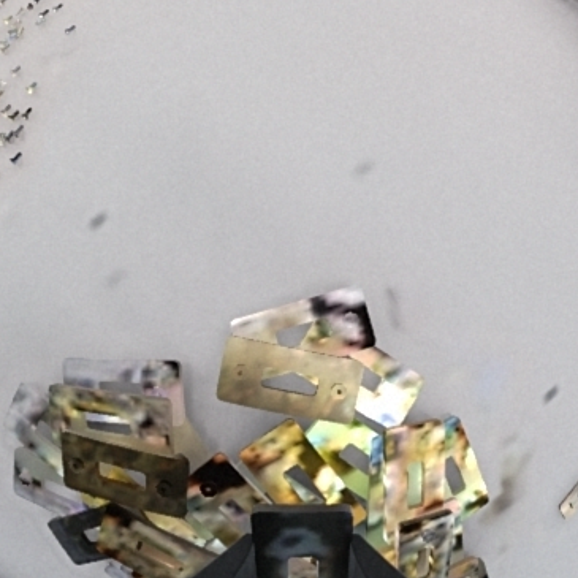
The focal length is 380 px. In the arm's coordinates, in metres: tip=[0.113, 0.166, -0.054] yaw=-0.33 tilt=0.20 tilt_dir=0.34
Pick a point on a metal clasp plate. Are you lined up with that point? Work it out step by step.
Metal clasp plate: at (420, 534)
Where the gripper would land: (286, 493)
Error right in the picture ≈ 0.047 m
Error up in the picture ≈ -0.020 m
Picture right, in the arm's axes = (cos(yaw), sin(yaw)) = (cos(-0.33), sin(-0.33)) = (0.946, -0.324)
Picture up, in the arm's axes = (-sin(yaw), cos(yaw)) = (0.324, 0.946)
Move = error right × picture right + error up × picture up = 0.047 × (0.946, -0.324) + (-0.020) × (0.324, 0.946) = (0.038, -0.034) m
New position = tip + move = (0.113, 0.166) + (0.038, -0.034) = (0.151, 0.132) m
Distance to move = √(0.038² + (-0.034)²) = 0.051 m
Lined up (within 0.02 m)? 0.051 ≥ 0.02, so no
